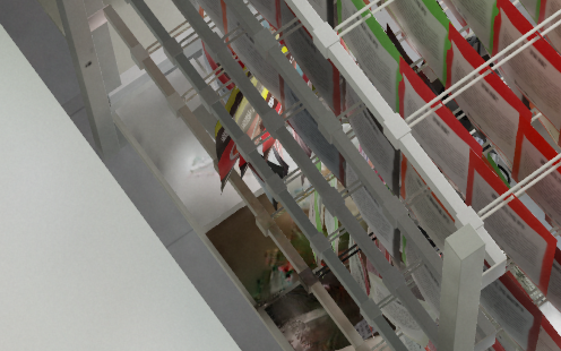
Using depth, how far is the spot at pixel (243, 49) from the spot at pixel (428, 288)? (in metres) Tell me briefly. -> It comes to 0.4 meters.
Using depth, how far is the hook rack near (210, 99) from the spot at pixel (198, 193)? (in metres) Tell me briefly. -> It comes to 0.6 meters.
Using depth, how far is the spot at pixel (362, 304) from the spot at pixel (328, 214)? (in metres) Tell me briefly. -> It comes to 0.5 meters.
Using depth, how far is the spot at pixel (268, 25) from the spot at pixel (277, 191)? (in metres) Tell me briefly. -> It comes to 0.5 meters.
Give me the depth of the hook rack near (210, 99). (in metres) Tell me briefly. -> I'd estimate 4.2 meters.
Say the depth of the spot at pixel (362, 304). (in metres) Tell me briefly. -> Around 4.1 meters.
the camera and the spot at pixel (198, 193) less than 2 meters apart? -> nope
